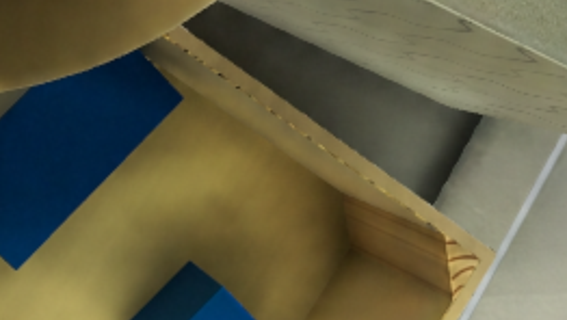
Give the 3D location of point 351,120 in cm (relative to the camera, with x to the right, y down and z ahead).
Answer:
(2.0, -1.2, 32.4)

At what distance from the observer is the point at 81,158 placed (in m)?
0.261

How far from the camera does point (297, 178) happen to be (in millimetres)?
316

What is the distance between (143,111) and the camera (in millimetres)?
265

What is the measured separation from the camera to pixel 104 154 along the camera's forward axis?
0.263m

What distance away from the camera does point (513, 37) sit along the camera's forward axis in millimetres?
187

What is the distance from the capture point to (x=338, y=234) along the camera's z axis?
1.062 ft

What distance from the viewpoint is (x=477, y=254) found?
0.274 meters

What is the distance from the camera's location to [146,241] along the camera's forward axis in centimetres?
30.1

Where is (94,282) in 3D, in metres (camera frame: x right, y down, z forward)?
(-0.052, 0.034, 0.297)

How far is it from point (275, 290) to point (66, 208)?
0.081m

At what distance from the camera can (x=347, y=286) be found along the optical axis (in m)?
0.316

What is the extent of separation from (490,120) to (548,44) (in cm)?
13.9

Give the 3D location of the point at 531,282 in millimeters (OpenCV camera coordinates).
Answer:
(72, 36, 323)
